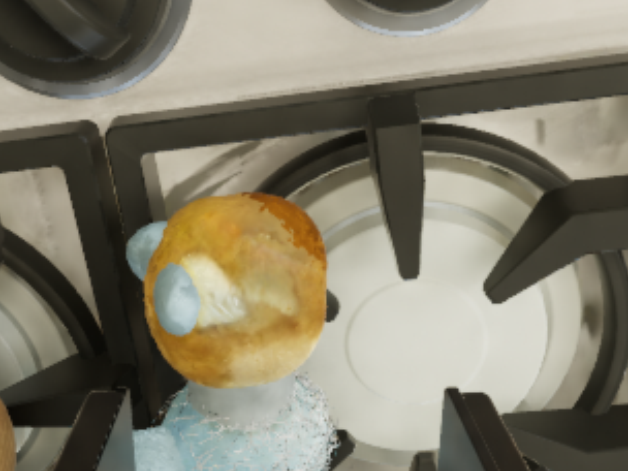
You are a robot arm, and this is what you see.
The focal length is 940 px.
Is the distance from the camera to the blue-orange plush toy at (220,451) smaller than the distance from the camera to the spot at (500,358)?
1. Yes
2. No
1
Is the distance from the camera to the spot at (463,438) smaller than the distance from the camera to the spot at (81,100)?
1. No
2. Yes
2
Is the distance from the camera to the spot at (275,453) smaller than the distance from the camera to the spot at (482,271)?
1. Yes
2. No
1
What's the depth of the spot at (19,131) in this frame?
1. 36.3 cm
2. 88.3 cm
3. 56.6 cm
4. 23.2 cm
4
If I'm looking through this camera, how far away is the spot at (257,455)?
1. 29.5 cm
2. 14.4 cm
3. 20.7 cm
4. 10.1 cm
3
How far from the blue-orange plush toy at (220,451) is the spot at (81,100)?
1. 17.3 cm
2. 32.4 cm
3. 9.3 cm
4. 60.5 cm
3
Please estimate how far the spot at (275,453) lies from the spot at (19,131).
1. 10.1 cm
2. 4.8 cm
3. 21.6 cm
1
